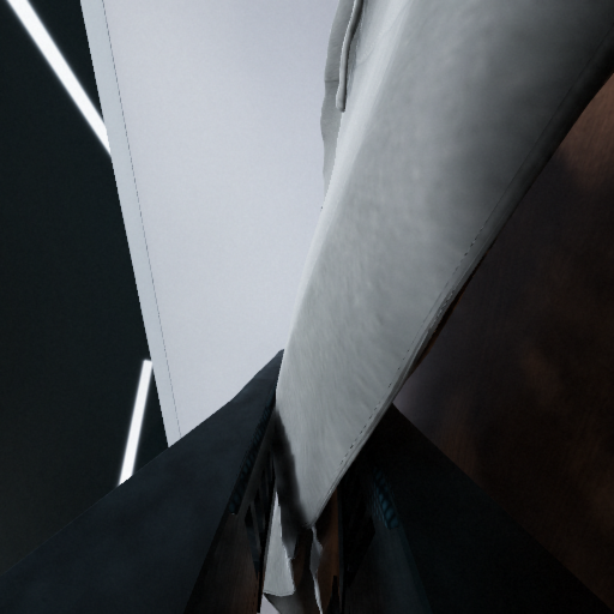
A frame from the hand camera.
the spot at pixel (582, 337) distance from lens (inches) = 5
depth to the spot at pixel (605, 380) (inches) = 4
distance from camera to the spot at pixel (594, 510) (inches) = 4
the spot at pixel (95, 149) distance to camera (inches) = 16
